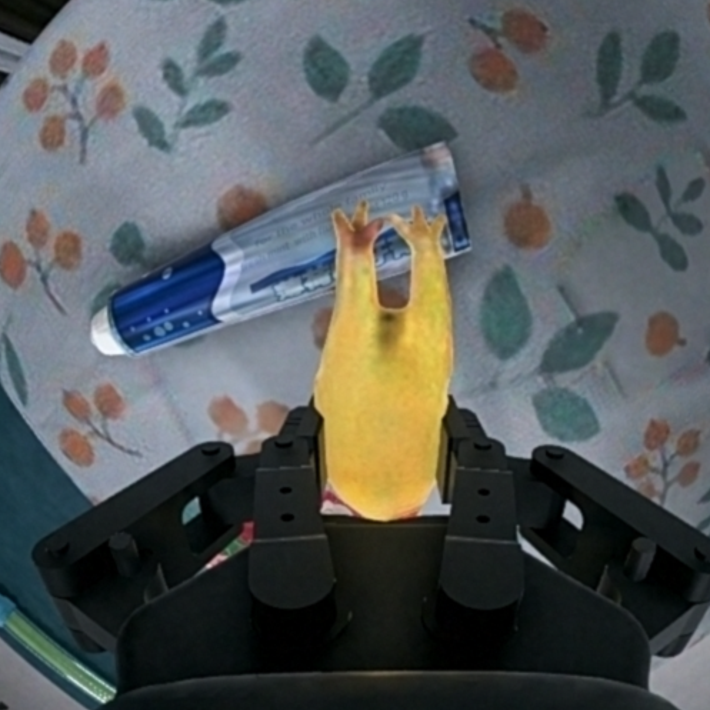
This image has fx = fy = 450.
[INFO] foreground pick, the yellow rubber chicken at 383,375 vs the spot at pixel 359,569: the spot at pixel 359,569
[INFO] the spot at pixel 590,447 depth: 228 millimeters
[INFO] lens-to-spot at pixel 226,473 distance: 105 millimeters
[INFO] more distant of the spot at pixel 402,542 / the spot at pixel 300,687: the spot at pixel 402,542
